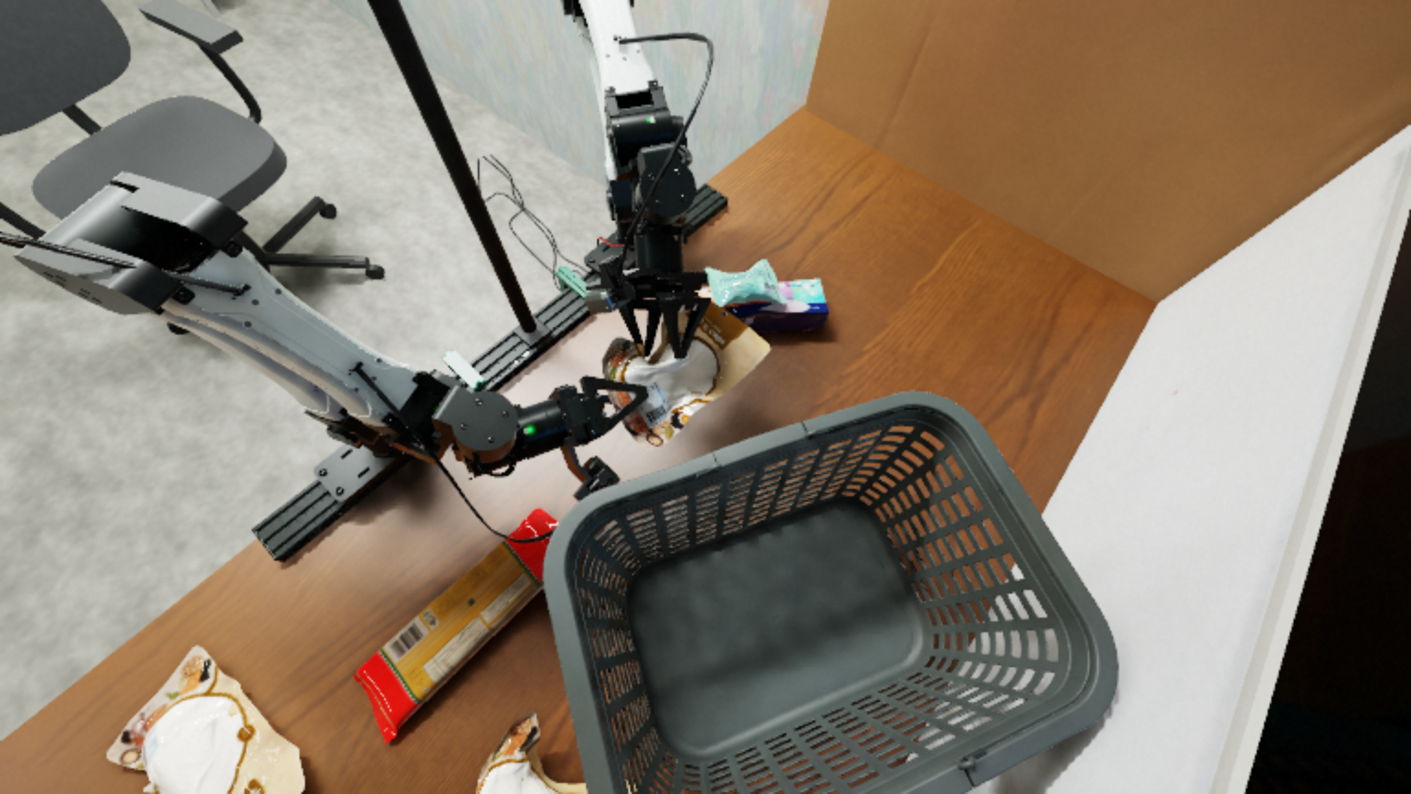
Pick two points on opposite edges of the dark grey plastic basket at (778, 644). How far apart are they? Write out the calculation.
True span: about 43.8 cm
Edge pixels: (567, 701), (1064, 553)
Apparent span = sqrt((1064 - 567)^2 + (701 - 553)^2) = 519 px
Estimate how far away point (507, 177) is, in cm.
201.4
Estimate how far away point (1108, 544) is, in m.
0.564
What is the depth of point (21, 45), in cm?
118.7
